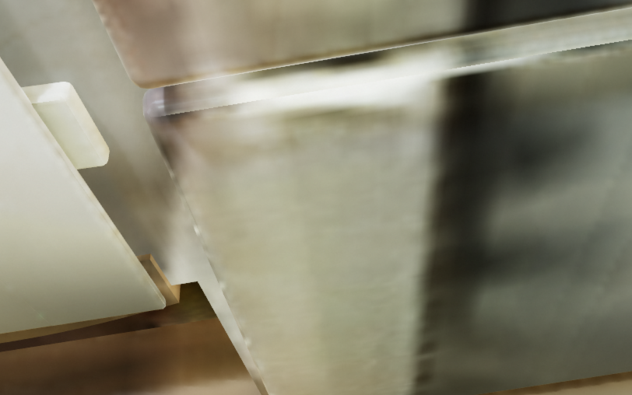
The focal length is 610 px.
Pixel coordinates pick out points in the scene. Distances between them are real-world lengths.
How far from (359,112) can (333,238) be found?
0.057 m

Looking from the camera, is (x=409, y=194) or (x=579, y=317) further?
(x=579, y=317)

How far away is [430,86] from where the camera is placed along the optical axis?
148 mm

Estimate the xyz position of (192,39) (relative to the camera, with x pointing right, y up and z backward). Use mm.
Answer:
(-24, 31, -120)

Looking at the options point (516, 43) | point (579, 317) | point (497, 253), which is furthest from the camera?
point (579, 317)

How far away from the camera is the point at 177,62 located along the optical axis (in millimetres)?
124

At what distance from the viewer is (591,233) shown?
21.4 cm

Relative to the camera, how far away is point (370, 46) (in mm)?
126

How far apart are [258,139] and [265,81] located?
1.6cm

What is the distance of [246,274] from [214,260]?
14 millimetres

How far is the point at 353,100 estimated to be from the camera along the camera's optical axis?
149mm

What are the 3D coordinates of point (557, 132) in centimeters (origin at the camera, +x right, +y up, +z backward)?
(6.7, 1.8, -16.7)

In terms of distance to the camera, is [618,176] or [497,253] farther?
[497,253]

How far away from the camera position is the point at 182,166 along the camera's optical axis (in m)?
0.162

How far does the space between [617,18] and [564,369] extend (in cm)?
23.6

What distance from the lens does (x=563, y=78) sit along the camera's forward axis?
151 mm

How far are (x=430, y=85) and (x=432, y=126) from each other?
15mm

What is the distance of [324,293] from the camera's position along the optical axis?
228 mm

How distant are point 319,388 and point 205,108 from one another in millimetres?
203

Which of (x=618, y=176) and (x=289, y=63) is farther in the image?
(x=618, y=176)

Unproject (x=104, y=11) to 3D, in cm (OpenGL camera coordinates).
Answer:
(-3.9, 3.4, -11.3)

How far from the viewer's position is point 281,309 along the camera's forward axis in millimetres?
234

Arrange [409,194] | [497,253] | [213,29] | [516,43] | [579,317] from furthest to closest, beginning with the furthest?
[579,317] > [497,253] > [409,194] > [516,43] > [213,29]
